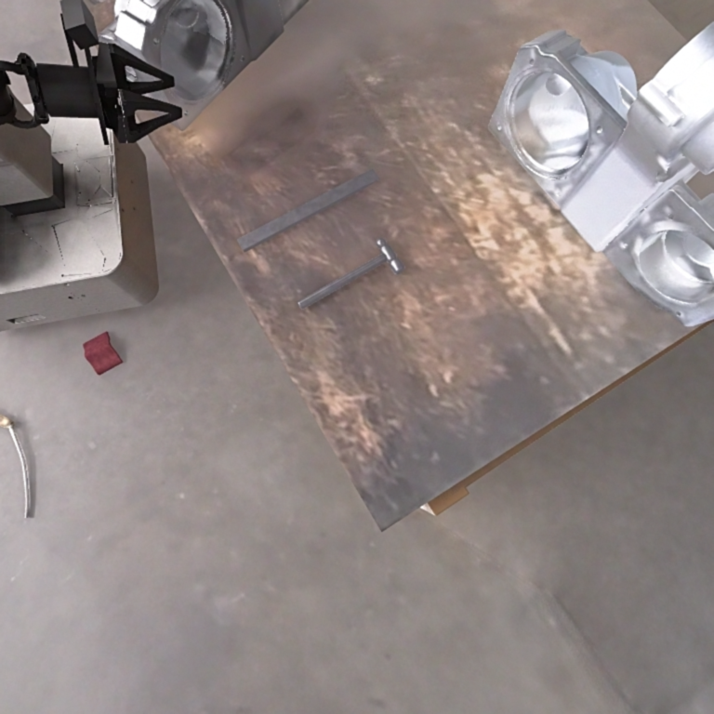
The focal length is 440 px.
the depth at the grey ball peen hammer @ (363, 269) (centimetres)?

around 69.6cm

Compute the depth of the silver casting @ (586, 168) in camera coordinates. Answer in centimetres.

around 65.0cm

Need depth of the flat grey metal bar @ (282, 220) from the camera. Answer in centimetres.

around 72.4cm

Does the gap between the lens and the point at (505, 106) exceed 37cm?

yes

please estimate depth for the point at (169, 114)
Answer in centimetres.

around 59.2cm

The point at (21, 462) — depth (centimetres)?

around 110.8cm

